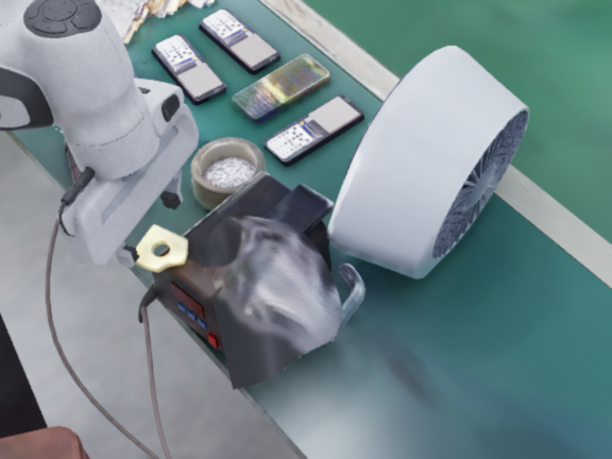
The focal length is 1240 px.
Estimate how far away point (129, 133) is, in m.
1.187
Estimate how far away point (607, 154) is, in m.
1.504
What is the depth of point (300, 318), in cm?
128.6
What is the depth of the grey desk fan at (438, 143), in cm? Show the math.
Actual size ≈ 23.8 cm
Edges: (368, 262), (484, 69)
Size in pixels = sqrt((484 - 368)^2 + (262 - 69)^2) = 225 px
Depth = focal length * actual size / size in pixels = 1240 * 23.8 / 225 = 131.2 cm
